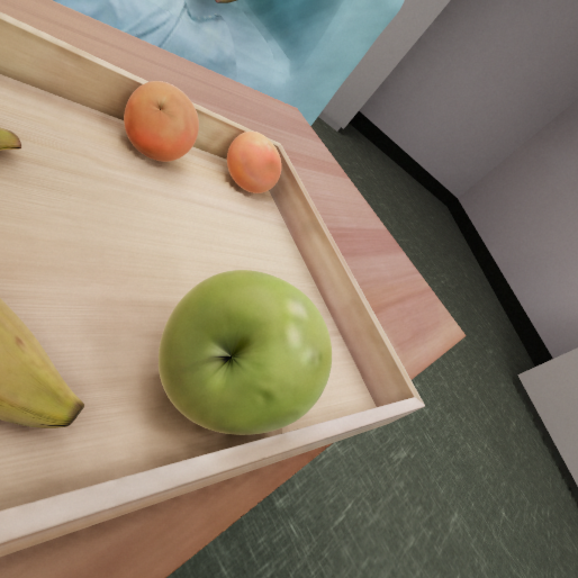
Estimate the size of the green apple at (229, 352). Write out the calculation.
Actual size ≈ 7.5 cm
Edges: (158, 352), (331, 352)
Size in pixels = 331 - 158 = 173 px
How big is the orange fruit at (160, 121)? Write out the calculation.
Actual size ≈ 5.3 cm
Edges: (135, 147), (186, 96)
Size in pixels = √((186 - 135)² + (147 - 96)²) = 72 px
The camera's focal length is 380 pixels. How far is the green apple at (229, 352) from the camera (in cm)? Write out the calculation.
Distance from the camera = focal length · actual size / size in pixels = 380 · 7.5 / 173 = 16.5 cm
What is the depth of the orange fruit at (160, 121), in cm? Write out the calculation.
Distance from the camera = focal length · actual size / size in pixels = 380 · 5.3 / 72 = 28.0 cm
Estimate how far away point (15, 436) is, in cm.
14.4
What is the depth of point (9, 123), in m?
0.227
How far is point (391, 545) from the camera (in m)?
0.886
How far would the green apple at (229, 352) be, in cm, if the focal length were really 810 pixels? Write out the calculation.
Distance from the camera = focal length · actual size / size in pixels = 810 · 7.5 / 173 = 35.1 cm
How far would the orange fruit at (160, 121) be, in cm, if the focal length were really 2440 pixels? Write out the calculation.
Distance from the camera = focal length · actual size / size in pixels = 2440 · 5.3 / 72 = 179.6 cm
